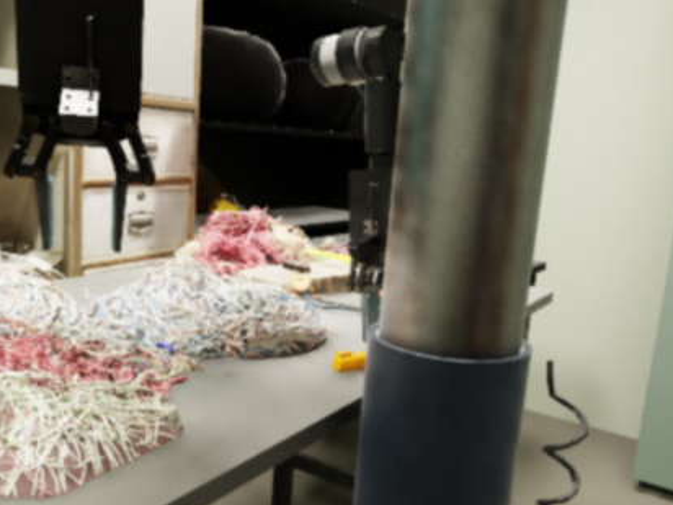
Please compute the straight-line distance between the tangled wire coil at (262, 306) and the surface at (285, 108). 5.5 feet
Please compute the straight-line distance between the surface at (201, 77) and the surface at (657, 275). 5.6 feet
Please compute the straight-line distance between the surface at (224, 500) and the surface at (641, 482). 4.3 feet
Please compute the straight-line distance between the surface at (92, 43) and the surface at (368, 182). 1.3 feet
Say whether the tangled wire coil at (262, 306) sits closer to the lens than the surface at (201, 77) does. Yes
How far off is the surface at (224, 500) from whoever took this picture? 6.4 feet
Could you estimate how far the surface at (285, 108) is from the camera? 8.5 feet
